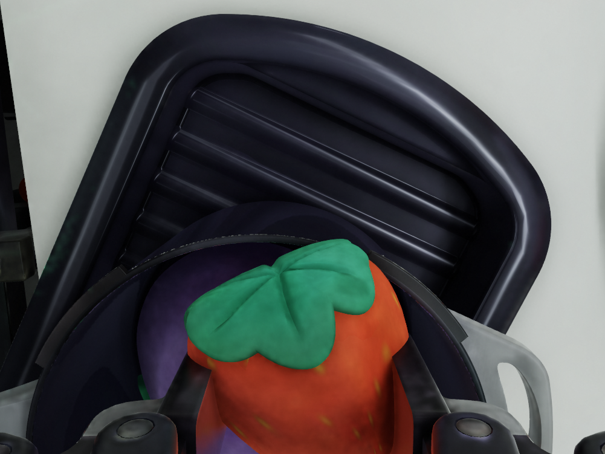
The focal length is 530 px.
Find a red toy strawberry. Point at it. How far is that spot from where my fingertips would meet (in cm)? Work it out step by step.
Where the fingertips would meet: at (302, 369), depth ≈ 12.4 cm
Red toy strawberry: at (320, 323), depth ≈ 9.7 cm
Ahead = object depth − fingertip depth = 9.7 − 12.4 = -2.7 cm
Right of the fingertips ≈ 0.3 cm
Down from the fingertips ≈ -1.7 cm
Distance = √(ahead² + right² + down²) = √((-2.7)² + 0.3² + (-1.7)²) = 3.2 cm
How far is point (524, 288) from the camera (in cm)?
18.1
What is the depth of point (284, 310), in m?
0.10
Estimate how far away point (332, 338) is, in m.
0.10
